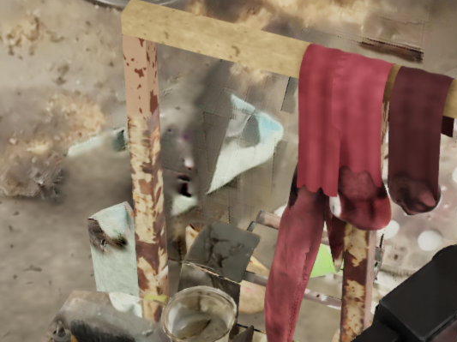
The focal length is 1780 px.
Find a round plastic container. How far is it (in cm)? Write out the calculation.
Position in the image: (216, 315)
Opposite edges: (161, 314), (236, 314)
Size in the image = 236 - 161 = 75 px
Real size ≈ 11.4 cm
Depth = focal length · real size / size in the image = 1780 · 11.4 / 75 = 270.6 cm
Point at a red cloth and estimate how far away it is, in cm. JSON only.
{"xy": [348, 103], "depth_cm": 234.0}
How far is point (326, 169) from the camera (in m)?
2.444
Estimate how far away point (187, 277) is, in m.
2.825
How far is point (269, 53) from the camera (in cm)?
235.7
